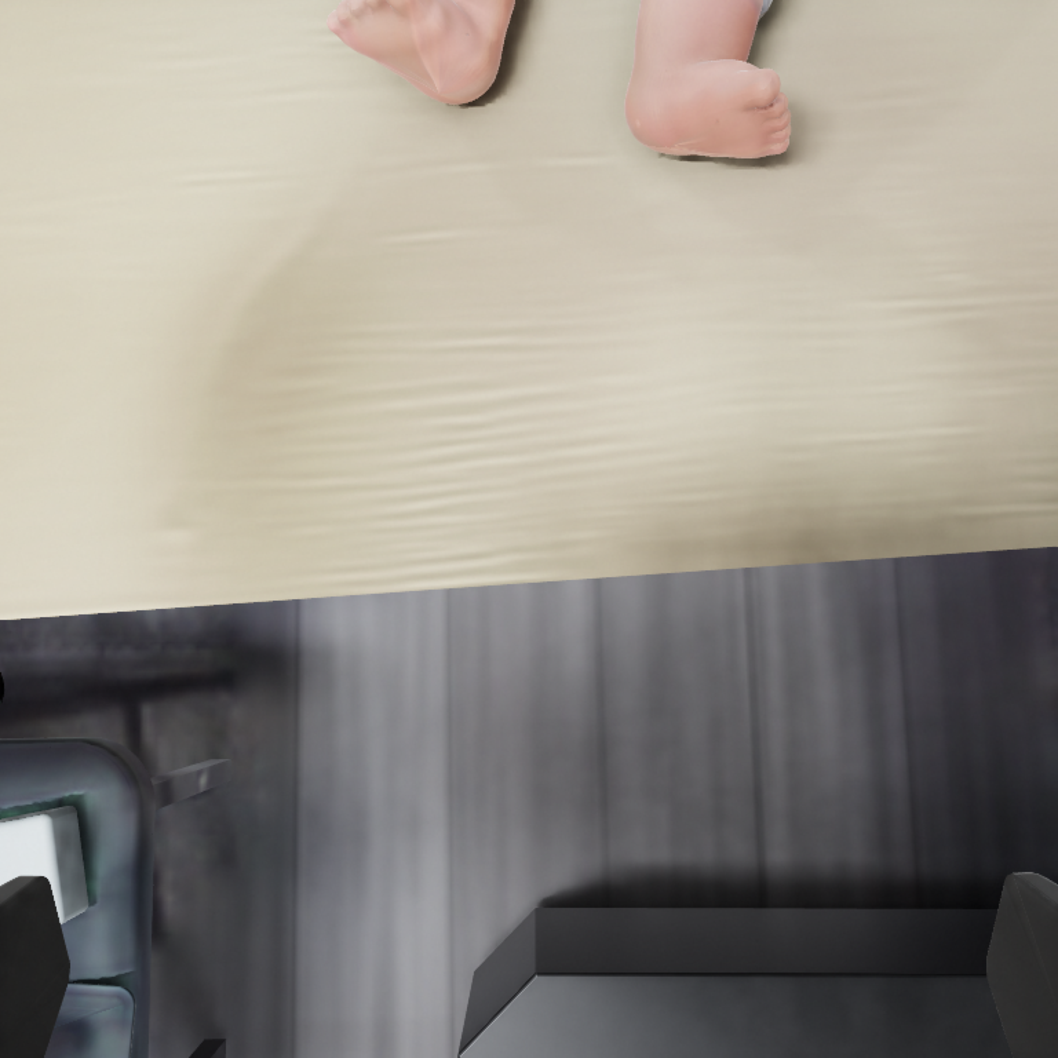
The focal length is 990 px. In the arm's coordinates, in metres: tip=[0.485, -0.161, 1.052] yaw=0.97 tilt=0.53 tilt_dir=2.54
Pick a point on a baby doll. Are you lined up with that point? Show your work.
Baby doll: at (726, 94)
Where the gripper would land: (534, 685)
Offset right in the image ≈ 0.062 m
Offset up in the image ≈ 0.199 m
Image right, in the arm's axes = (cos(yaw), sin(yaw)) = (cos(0.97), sin(0.97)) = (0.565, 0.825)
Image up, in the arm's axes = (-sin(yaw), cos(yaw)) = (-0.825, 0.565)
Move = offset right · image right + offset up · image up = 0.062 · (0.565, 0.825) + 0.199 · (-0.825, 0.565) = (-0.129, 0.164) m
New position = tip + move = (0.485, -0.161) + (-0.129, 0.164) = (0.356, 0.003) m
Length of the move = √((-0.129)² + 0.164²) = 0.209 m
Lined up (within 0.02 m)? 0.209 ≥ 0.02, so no
